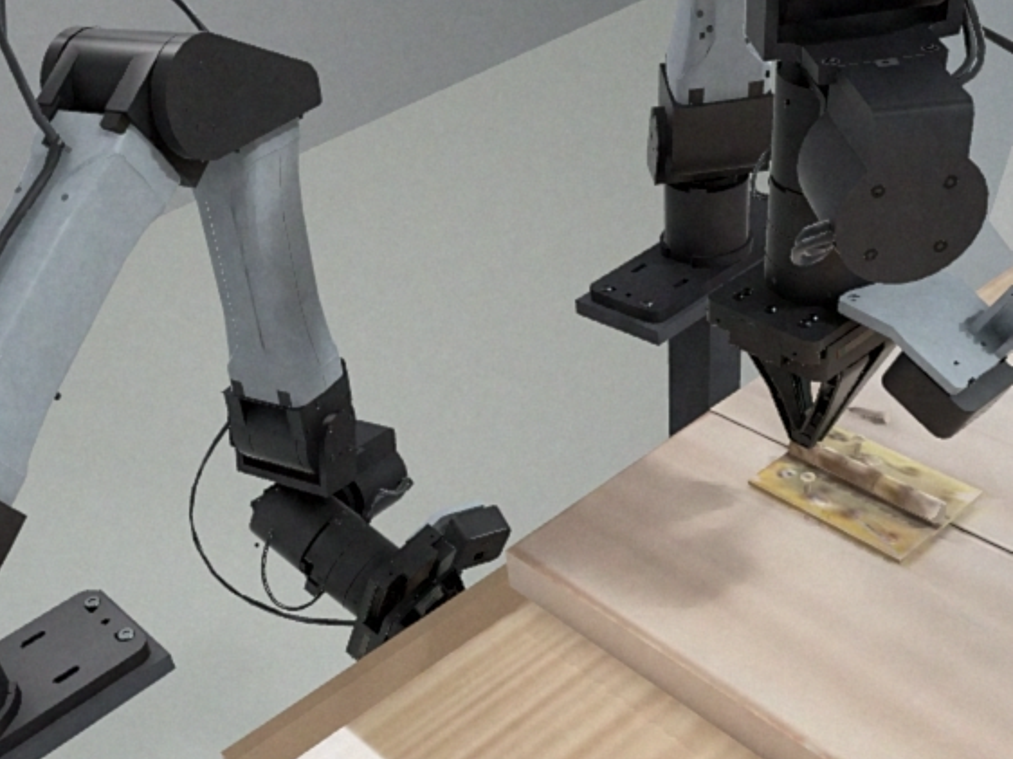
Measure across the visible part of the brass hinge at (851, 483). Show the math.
Actual size ≈ 9.8 cm
Endpoints: (787, 451), (942, 528)
Size in pixels = √((942 − 787)² + (528 − 451)²) = 173 px
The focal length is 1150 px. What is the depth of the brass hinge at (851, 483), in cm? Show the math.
Depth = focal length × actual size ÷ size in pixels = 1150 × 9.8 ÷ 173 = 65.1 cm
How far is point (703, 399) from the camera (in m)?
0.942
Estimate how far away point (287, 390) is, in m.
0.735
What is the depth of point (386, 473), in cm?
86.3
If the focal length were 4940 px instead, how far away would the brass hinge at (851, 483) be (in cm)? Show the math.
Depth = focal length × actual size ÷ size in pixels = 4940 × 9.8 ÷ 173 = 279.8 cm
